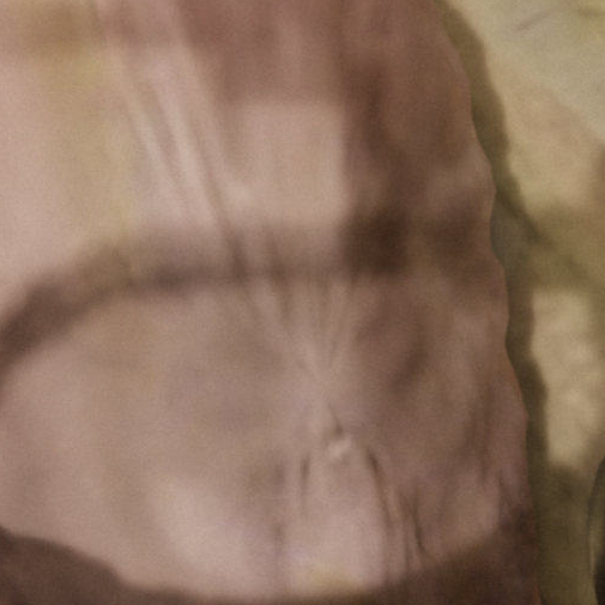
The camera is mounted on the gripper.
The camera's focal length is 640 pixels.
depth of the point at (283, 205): 7.1 centimeters.
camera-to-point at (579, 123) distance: 12.5 centimeters.
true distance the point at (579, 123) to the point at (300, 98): 7.9 centimeters.
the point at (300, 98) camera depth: 7.0 centimeters.
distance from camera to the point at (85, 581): 7.8 centimeters.
